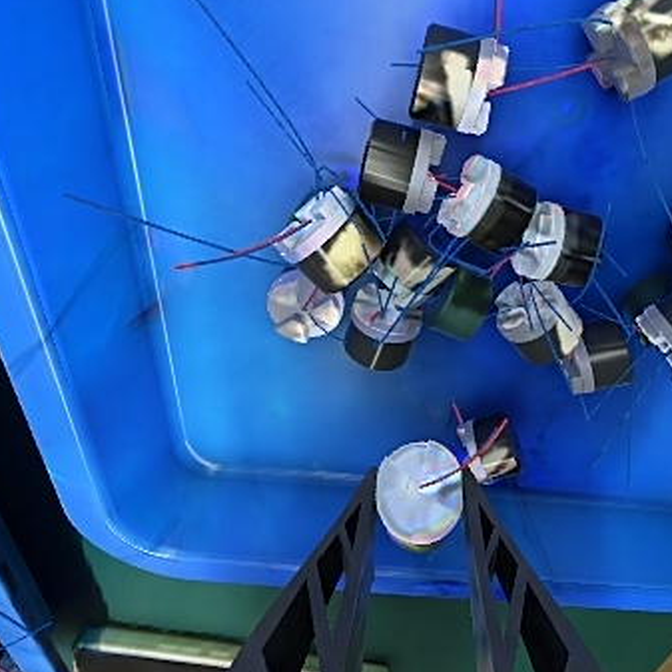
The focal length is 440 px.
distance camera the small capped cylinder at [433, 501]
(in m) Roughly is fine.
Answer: roughly 0.10 m
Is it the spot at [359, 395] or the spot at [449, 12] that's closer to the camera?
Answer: the spot at [449, 12]
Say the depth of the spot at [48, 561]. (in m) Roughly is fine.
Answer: roughly 0.26 m
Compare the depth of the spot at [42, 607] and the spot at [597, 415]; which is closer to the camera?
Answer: the spot at [597, 415]
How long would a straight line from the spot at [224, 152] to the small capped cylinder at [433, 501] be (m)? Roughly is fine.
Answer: roughly 0.10 m
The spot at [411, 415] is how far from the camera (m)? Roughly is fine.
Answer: roughly 0.16 m
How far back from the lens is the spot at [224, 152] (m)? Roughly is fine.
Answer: roughly 0.11 m
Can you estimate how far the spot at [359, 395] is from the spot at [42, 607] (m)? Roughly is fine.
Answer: roughly 0.21 m
